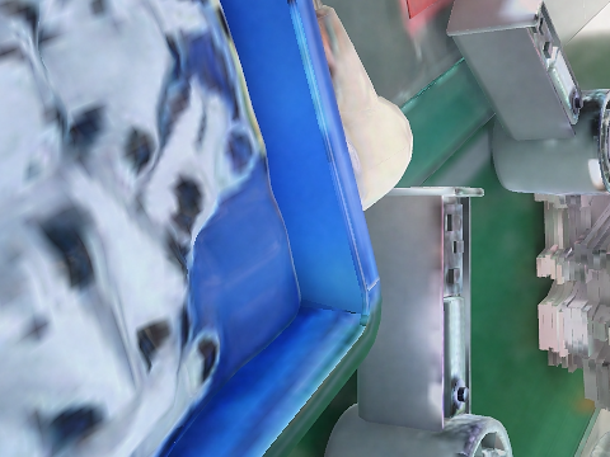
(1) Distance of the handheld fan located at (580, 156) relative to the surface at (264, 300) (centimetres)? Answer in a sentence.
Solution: The handheld fan located at (580, 156) lies at a distance from the surface at (264, 300) of about 25.9 cm.
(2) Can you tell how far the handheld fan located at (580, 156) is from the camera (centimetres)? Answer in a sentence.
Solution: The camera is separated from the handheld fan located at (580, 156) by 45.8 cm.
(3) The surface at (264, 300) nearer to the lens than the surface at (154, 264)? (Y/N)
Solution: N
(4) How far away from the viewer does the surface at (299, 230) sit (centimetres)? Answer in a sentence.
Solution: From the viewpoint of this photo, the surface at (299, 230) is 27.1 cm away.
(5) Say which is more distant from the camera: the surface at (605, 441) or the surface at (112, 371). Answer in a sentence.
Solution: In terms of distance to the camera, between the surface at (605, 441) and the surface at (112, 371) the larger belongs to the surface at (605, 441).
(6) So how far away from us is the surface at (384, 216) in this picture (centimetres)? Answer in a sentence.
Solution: In camera coordinates, the surface at (384, 216) has a depth of 34.3 cm.
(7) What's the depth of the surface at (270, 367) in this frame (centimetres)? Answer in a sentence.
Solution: From the viewpoint of this photo, the surface at (270, 367) is 26.0 cm away.
